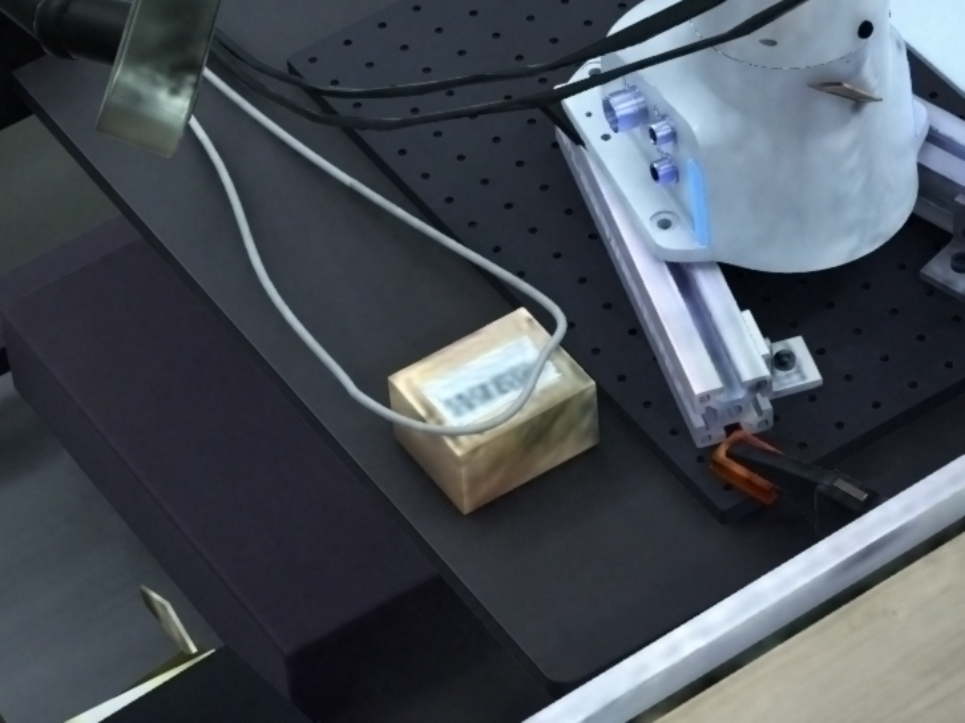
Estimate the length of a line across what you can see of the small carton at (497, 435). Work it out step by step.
Actual size ≈ 10.6 cm
Edge pixels: (425, 470), (596, 389)
Apparent size = sqrt((596 - 425)^2 + (470 - 389)^2) = 189 px
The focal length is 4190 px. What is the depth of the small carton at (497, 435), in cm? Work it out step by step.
Depth = focal length * actual size / apparent size = 4190 * 10.6 / 189 = 235.0 cm
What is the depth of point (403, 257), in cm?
246.7
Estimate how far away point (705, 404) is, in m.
2.30
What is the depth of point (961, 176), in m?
2.39
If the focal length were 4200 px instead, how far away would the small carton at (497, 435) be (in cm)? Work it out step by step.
Depth = focal length * actual size / apparent size = 4200 * 10.6 / 189 = 235.6 cm
